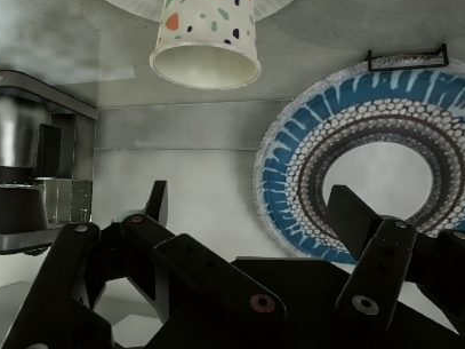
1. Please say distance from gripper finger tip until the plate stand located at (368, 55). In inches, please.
14.6 inches
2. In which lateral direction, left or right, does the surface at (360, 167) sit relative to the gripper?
right
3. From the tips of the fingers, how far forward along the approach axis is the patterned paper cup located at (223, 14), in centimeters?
8.2 centimeters
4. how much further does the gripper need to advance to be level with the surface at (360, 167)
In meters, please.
0.322 meters
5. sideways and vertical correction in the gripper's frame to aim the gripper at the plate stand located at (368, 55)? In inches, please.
8.4 inches to the right; 2.3 inches up
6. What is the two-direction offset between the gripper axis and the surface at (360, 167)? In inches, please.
10.1 inches to the right; 4.7 inches down
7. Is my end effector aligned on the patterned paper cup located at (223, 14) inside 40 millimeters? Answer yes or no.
no
